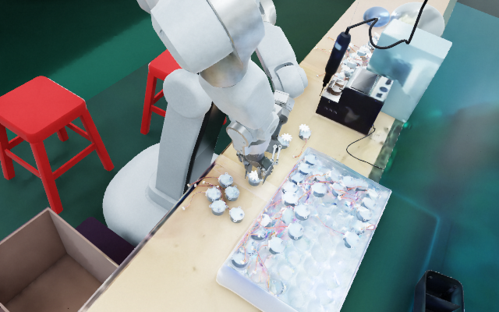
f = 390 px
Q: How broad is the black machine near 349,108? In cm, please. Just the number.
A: 18.5
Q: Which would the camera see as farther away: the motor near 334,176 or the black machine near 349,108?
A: black machine
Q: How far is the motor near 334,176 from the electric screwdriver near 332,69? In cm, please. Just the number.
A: 39.5
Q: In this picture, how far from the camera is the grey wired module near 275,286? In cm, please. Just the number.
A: 82.6
